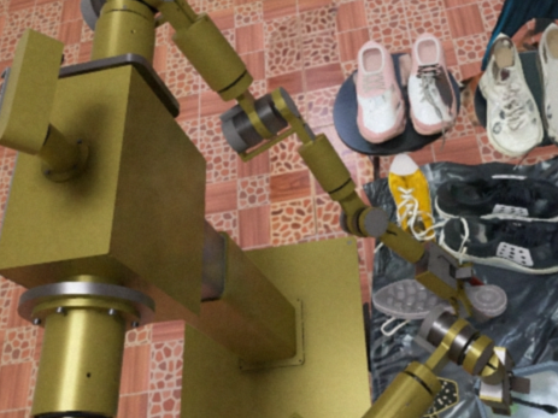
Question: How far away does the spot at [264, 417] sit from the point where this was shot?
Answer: 1.62 m

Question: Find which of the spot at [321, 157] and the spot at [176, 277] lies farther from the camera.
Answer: The spot at [321, 157]

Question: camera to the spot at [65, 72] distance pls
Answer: 0.97 m

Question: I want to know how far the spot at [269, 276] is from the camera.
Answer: 1.77 m

